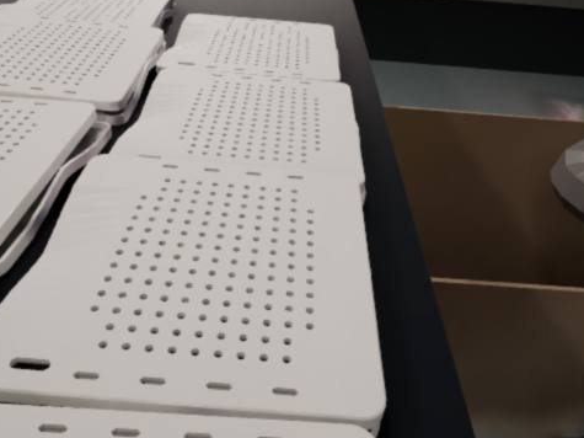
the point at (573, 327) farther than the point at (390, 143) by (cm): 22.0
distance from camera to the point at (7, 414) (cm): 11.6
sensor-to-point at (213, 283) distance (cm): 15.2
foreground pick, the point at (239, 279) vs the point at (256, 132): point at (239, 279)
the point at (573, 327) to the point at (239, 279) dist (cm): 43.3
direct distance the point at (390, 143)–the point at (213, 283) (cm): 14.3
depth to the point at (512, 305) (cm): 46.9
